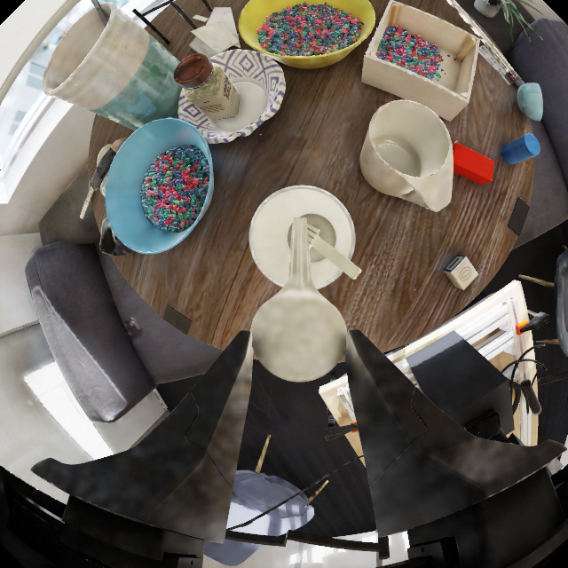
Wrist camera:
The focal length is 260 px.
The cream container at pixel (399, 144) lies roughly 29.7 cm from the fingertips.
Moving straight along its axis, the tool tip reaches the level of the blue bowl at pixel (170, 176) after 28.4 cm.
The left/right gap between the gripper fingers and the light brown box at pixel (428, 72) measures 19.3 cm right.
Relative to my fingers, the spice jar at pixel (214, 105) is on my left.
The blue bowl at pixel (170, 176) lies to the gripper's left.
